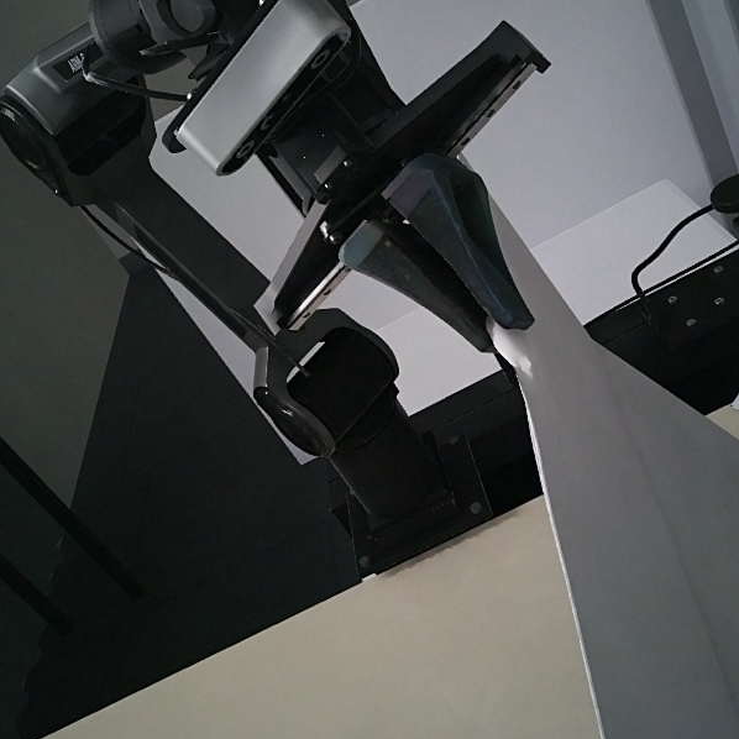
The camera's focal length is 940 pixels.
How far does the point at (738, 524) lie from the point of view of this shot? [centimetres] Leave out the unit.
55.8
Let me know the depth of the point at (355, 258). [centimetres] Leave out the unit.
38.3
Need the farther of the point at (266, 696) and the point at (565, 328) from the camera.
point at (266, 696)
